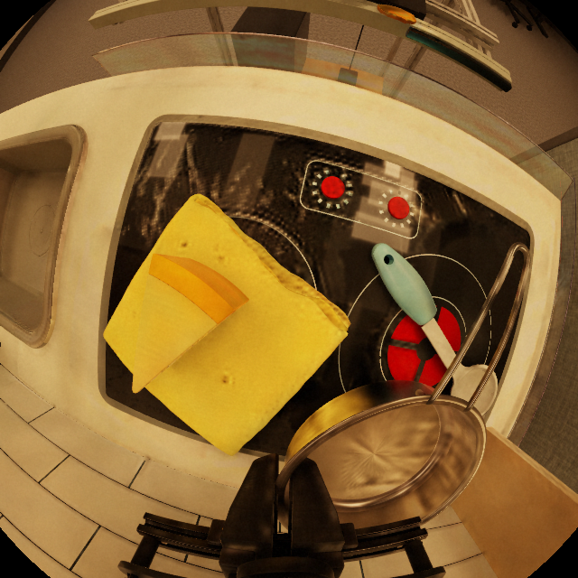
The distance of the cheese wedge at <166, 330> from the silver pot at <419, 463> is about 15 centimetres.
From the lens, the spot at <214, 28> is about 35 centimetres away.
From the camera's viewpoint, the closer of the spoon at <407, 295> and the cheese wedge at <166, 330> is the cheese wedge.
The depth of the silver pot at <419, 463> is 11 centimetres.
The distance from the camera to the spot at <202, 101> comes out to 13 centimetres.
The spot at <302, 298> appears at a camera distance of 12 centimetres.
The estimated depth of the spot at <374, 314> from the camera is 13 centimetres.
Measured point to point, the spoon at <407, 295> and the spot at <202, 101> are 17 centimetres apart.
